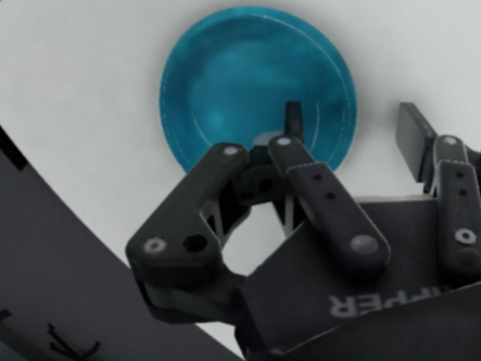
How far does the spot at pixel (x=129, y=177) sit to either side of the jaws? 5 in to the left
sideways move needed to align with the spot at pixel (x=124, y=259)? 6 in to the left
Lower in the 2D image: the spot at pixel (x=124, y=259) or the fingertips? the spot at pixel (x=124, y=259)
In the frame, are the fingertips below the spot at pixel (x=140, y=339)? nope
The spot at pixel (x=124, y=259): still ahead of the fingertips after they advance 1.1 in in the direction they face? nope
